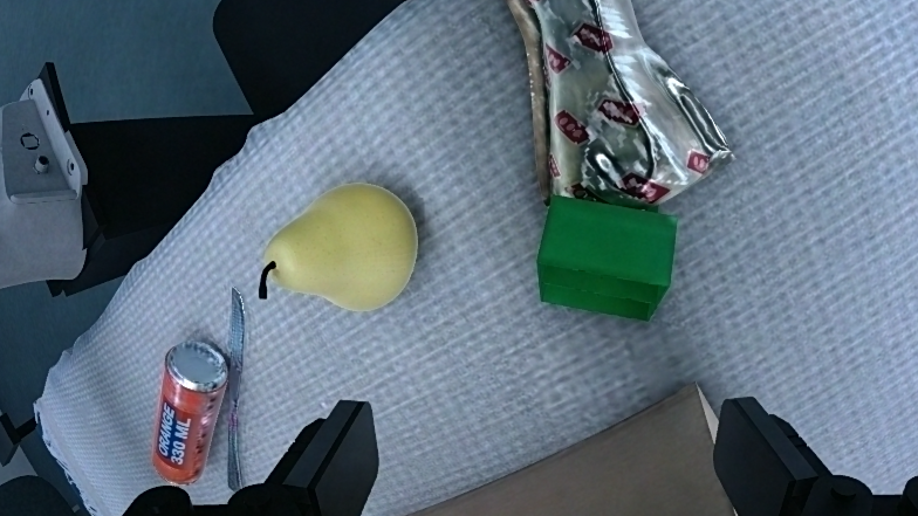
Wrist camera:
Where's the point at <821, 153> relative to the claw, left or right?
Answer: It's right for the point at <821, 153>.
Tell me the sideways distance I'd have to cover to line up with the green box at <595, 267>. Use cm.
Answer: Approximately 2.6 centimeters to the right.
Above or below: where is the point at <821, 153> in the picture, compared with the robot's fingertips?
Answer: In the picture, the point at <821, 153> is above the robot's fingertips.
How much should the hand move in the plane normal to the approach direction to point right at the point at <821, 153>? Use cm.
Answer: It's 16.5 centimeters to the right and 6.8 centimeters up in the gripper's frame.
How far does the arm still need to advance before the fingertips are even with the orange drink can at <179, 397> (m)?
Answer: About 0.182 meters, forward only.
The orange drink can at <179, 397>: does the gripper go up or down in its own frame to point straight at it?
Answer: It's down.
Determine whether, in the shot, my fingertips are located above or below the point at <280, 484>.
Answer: In the shot, the fingertips are above the point at <280, 484>.
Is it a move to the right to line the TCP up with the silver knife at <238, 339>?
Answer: no
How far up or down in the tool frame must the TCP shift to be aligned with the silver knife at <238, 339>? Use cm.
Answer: It's 8.0 centimeters down in the gripper's frame.
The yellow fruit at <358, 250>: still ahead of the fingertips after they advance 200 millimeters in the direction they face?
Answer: no
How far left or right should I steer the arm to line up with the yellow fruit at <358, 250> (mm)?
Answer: Around 91 millimeters to the left.
